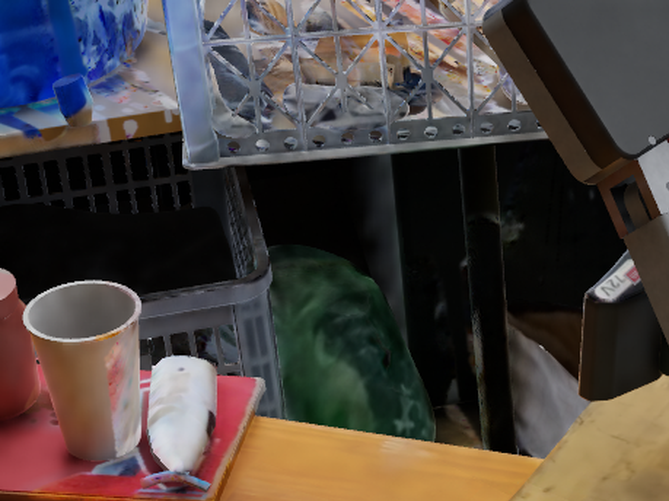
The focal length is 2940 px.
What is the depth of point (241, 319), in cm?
233.8
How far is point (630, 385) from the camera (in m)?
1.685
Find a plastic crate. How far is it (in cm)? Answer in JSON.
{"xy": [449, 64], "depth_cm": 226.4}
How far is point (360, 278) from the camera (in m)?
2.465
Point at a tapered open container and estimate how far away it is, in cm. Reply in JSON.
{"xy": [98, 373], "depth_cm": 172.6}
